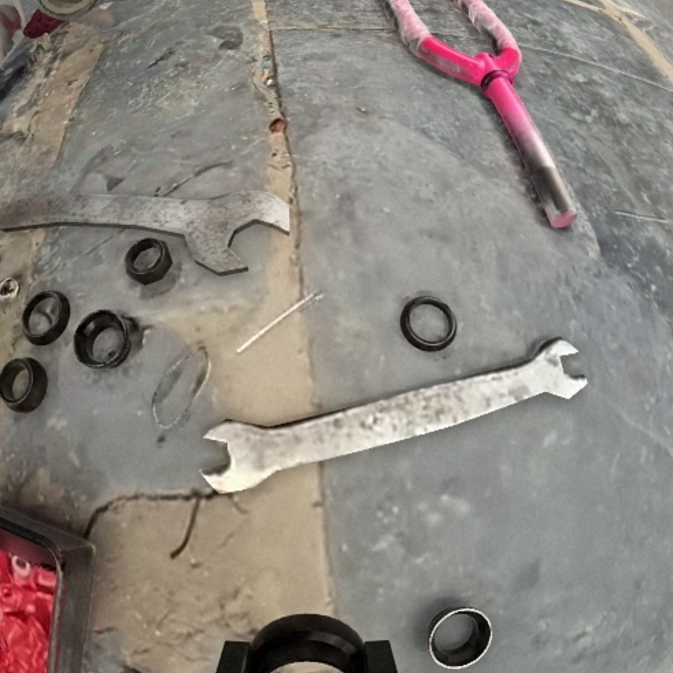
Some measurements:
Prompt: Tell me how far it is between the spot at pixel x=199, y=203 and the pink bicycle fork at x=439, y=54. Answer in m. Leave out the unit.
Response: 0.268

Prompt: Tell me how far it is between the long silver wrench at x=284, y=451 and the black headset cup at x=339, y=653. Answer in m. Leave out the unit.
Response: 0.135

Prompt: Tell me how far it is between the spot at pixel x=30, y=209 and the large grey wrench at x=210, y=239. Answer in m. Leave out the unit.
Response: 0.170

Prompt: Tell me how far it is between the spot at pixel x=248, y=462 and the spot at pixel x=8, y=365. Answer in m. Leave out the unit.
Response: 0.178

Prompt: Tell me how far it is between the spot at pixel x=551, y=350 and the spot at pixel x=498, y=402. Answer in m. Leave out the unit.
Response: 0.056

